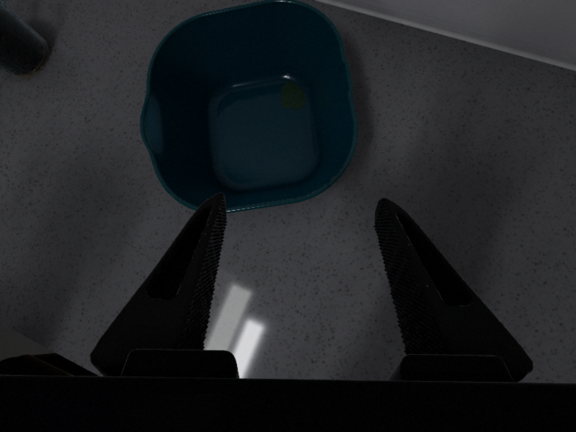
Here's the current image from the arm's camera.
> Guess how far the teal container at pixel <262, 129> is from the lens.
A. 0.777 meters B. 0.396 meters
B.
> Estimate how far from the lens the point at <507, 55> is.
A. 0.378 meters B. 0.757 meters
A.
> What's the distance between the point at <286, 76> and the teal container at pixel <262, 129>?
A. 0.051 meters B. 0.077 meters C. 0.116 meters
B.
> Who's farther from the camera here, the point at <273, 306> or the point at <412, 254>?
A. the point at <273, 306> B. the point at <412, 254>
A.
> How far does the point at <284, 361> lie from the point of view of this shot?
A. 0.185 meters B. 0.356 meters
B.
